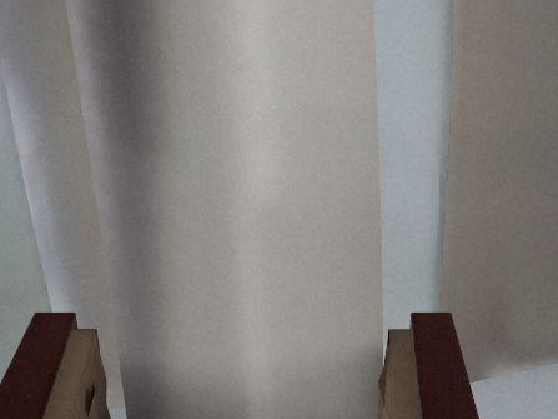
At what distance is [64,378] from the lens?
9.1cm

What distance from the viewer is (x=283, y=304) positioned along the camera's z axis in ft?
0.302

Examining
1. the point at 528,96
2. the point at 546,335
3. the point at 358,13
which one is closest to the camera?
the point at 358,13

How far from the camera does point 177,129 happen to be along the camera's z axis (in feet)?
0.277

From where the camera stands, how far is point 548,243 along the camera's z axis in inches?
9.11

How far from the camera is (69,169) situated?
0.229 meters

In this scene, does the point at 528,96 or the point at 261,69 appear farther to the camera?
the point at 528,96

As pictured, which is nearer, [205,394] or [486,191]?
[205,394]

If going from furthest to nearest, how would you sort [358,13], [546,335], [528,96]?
[546,335]
[528,96]
[358,13]

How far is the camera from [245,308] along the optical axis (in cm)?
9.2

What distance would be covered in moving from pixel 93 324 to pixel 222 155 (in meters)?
0.170

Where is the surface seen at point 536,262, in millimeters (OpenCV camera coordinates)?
(54, 11, 234)

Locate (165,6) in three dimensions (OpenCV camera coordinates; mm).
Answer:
(-8, -14, 80)

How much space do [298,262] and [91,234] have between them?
15.2 centimetres

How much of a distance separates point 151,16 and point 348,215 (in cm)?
2.2

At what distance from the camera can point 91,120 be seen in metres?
0.084

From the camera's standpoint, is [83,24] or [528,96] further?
[528,96]

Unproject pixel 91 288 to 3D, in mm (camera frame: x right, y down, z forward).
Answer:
(-40, 17, 243)

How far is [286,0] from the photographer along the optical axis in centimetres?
7.9

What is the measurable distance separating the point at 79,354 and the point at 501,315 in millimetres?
161

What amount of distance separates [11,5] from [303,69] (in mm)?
142

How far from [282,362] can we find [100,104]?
2.7 cm

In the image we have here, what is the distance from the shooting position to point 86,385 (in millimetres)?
93
